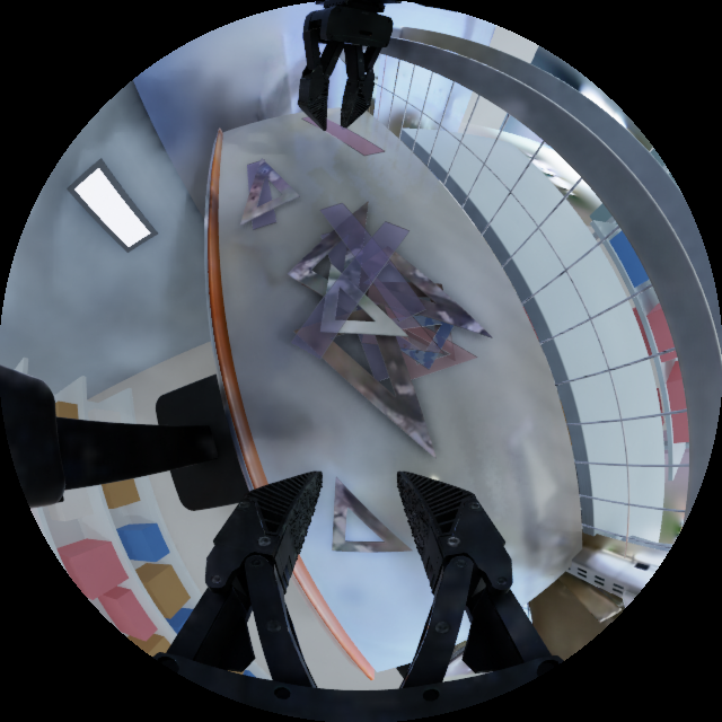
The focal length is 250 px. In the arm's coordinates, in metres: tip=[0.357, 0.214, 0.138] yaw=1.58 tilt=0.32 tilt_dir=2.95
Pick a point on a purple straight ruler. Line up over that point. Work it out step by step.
Purple straight ruler: pixel (316, 325)
Where the gripper would land: (356, 464)
Offset right in the image: about -0.033 m
Offset up in the image: about 0.108 m
Image right, in the arm's axes = (cos(yaw), sin(yaw)) = (cos(1.58), sin(1.58)) = (-0.009, 1.000)
Image up, in the arm's axes = (-sin(yaw), cos(yaw)) = (-1.000, -0.009)
Move = offset right * image right + offset up * image up = -0.033 * (-0.009, 1.000) + 0.108 * (-1.000, -0.009) = (-0.108, -0.034) m
New position = tip + move = (0.357, 0.214) + (-0.108, -0.034) = (0.249, 0.180) m
Distance to move = sqrt((-0.108)^2 + (-0.034)^2) = 0.113 m
Already lined up (within 0.02 m)? 0.113 >= 0.02, so no
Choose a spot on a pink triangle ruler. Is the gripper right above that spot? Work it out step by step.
Pink triangle ruler: pixel (459, 358)
Where the gripper would land: (356, 464)
Offset right in the image: about 0.091 m
Offset up in the image: about 0.087 m
Image right, in the arm's axes = (cos(yaw), sin(yaw)) = (cos(1.58), sin(1.58)) = (-0.009, 1.000)
Image up, in the arm's axes = (-sin(yaw), cos(yaw)) = (-1.000, -0.009)
Move = offset right * image right + offset up * image up = 0.091 * (-0.009, 1.000) + 0.087 * (-1.000, -0.009) = (-0.088, 0.090) m
New position = tip + move = (0.357, 0.214) + (-0.088, 0.090) = (0.269, 0.304) m
Distance to move = sqrt((-0.088)^2 + 0.090^2) = 0.126 m
Lined up (within 0.02 m)? 0.126 >= 0.02, so no
